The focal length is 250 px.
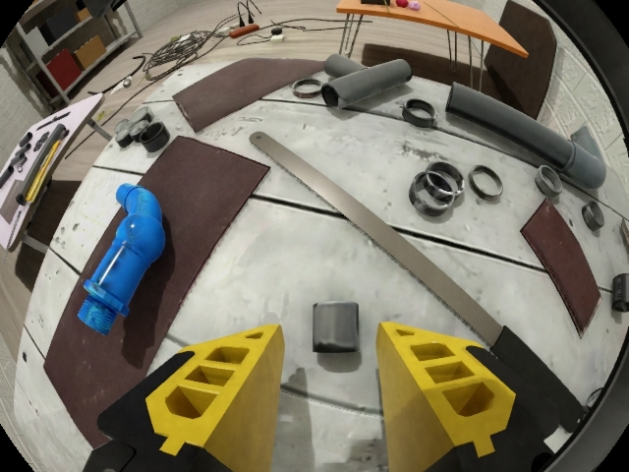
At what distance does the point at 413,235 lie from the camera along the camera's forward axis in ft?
0.456

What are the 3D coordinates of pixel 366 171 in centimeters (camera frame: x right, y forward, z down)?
(3.4, 16.0, -4.2)

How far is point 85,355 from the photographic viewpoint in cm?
11.4

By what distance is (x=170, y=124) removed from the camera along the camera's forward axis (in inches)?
8.05

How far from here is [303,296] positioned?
0.129 metres

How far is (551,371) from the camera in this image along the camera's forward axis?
9.0 centimetres

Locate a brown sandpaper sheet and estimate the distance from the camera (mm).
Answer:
[216, 88], 221 mm

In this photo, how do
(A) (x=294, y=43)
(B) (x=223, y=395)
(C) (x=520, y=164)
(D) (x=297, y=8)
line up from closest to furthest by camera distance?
1. (B) (x=223, y=395)
2. (C) (x=520, y=164)
3. (A) (x=294, y=43)
4. (D) (x=297, y=8)

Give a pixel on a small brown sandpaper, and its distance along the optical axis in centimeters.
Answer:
(563, 262), 11.6 centimeters

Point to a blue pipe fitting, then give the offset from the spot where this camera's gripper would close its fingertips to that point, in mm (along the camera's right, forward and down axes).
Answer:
(134, 249), offset (-104, 22, -31)

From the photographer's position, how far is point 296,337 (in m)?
0.120

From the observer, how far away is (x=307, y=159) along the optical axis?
6.60 inches

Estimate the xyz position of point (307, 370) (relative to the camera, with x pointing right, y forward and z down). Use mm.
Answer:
(-4, 113, 66)

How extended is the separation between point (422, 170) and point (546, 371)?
15.9cm

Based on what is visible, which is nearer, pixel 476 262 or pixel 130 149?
pixel 476 262

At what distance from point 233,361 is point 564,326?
0.654 ft

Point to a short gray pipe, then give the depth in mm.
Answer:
(336,334), 100 mm

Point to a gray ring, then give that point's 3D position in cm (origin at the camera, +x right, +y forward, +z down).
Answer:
[431, 122], at (9.3, 17.2, -9.0)

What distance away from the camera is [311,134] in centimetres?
17.9

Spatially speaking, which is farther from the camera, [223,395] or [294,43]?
[294,43]

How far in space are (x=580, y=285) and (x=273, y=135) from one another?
0.858ft

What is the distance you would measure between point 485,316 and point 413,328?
72mm
